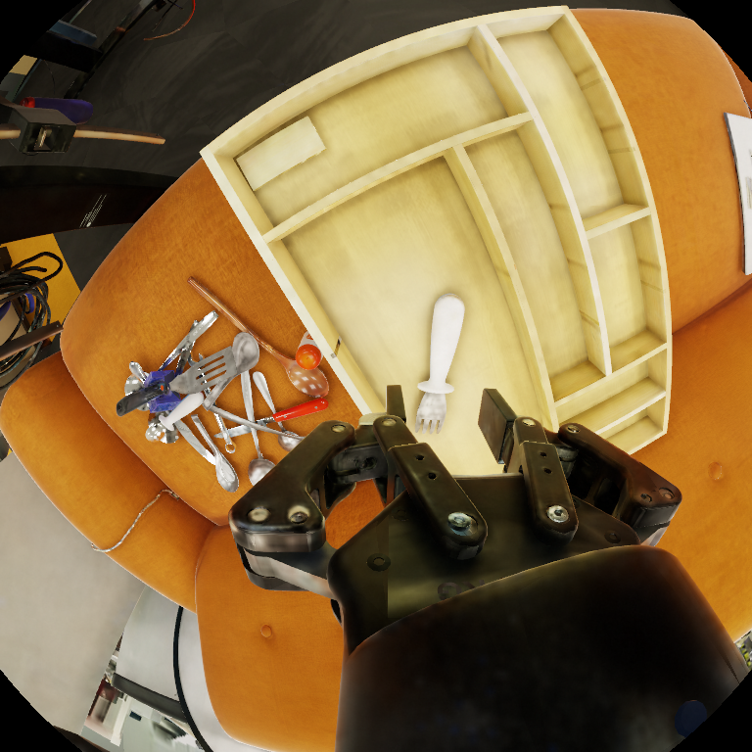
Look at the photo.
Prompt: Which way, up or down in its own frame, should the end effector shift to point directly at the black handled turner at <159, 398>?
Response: down

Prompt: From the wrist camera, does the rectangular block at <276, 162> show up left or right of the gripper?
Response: left

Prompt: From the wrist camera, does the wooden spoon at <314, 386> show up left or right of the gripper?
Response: left

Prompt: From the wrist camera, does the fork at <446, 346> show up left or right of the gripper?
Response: right

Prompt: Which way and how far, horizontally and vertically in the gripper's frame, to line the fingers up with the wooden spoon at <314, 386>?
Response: left by 11.8 cm; down by 9.0 cm

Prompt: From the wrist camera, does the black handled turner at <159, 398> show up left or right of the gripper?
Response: left

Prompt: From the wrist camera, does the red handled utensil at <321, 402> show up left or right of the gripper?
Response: left

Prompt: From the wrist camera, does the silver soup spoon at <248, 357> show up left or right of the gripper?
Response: left

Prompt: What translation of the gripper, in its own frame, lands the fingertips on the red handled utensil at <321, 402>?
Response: left by 10.8 cm; down by 10.9 cm; forward by 23.2 cm

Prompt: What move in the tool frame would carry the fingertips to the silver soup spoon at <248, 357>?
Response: left by 20.4 cm; down by 4.8 cm; forward by 23.5 cm

